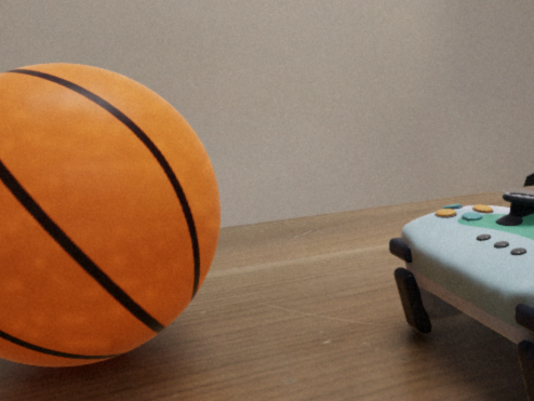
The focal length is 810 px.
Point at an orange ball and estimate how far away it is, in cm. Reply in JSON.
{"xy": [92, 267], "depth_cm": 26.6}
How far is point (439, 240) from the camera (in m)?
0.310
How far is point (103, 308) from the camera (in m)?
0.274
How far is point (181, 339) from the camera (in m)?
0.339
